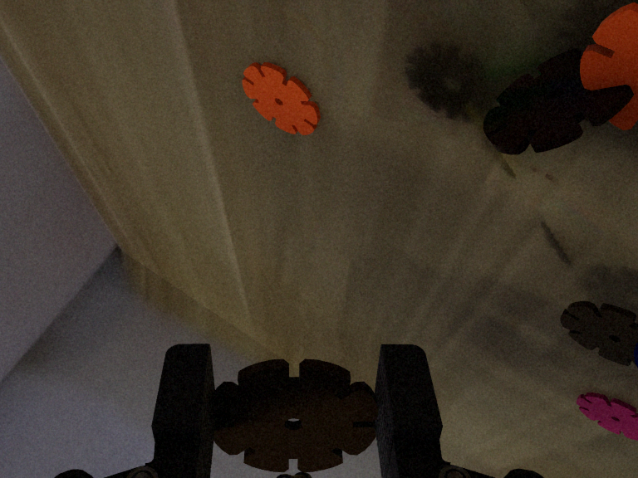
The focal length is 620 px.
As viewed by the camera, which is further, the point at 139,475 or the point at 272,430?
the point at 272,430

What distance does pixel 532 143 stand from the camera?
4.94 inches

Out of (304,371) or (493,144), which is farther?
(493,144)

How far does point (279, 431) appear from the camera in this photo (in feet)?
0.388

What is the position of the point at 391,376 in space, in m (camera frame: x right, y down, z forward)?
(0.012, 0.023, 0.107)

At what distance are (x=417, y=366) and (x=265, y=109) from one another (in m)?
0.147

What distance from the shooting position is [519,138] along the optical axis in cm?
13.0

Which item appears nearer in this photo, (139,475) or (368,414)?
(139,475)

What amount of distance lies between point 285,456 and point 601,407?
19.9cm

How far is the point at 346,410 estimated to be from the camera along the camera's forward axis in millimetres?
115

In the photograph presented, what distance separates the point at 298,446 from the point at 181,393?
1.21 inches

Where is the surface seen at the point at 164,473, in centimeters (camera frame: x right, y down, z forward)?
(-2.4, 3.6, 9.4)

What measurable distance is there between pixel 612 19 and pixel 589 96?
1.7 cm

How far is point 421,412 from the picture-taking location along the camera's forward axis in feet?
0.332

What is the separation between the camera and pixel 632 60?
0.116 m

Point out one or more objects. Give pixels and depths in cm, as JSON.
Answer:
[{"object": "dark slotted snowflake disc", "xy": [527, 107], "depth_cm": 13.6}, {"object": "brown snowflake block", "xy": [348, 407], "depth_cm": 11.5}, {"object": "orange snowflake block", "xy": [267, 102], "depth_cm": 22.7}]

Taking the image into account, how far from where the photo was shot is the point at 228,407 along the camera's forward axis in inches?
4.46

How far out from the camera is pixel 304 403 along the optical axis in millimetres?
113
